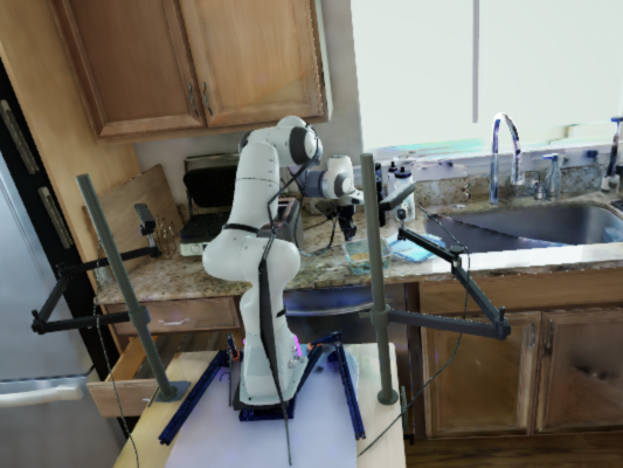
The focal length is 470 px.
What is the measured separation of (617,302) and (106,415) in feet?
6.035

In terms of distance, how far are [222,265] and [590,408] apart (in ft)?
5.277

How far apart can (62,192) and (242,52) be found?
77.9cm

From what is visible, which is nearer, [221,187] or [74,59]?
[74,59]

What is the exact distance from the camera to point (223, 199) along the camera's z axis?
212.9 centimetres

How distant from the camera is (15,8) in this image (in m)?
1.480

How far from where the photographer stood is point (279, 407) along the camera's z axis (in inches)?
47.09

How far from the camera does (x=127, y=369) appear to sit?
1790 mm

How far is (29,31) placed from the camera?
1532 mm

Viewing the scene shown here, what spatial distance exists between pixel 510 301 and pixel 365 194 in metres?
0.934

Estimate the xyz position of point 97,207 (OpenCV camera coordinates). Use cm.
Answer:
(-49.0, -6.0, 109.4)

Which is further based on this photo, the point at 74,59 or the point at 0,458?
the point at 0,458

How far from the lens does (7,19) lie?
1.443 m

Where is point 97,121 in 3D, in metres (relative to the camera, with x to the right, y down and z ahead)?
(-0.798, -0.422, 1.784)

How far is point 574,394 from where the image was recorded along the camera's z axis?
178.4 centimetres

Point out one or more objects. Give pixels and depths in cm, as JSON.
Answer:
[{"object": "sink cabinet door", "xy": [599, 374], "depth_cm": 173.2}]

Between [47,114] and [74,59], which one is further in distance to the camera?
[74,59]

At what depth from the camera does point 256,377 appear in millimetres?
1186
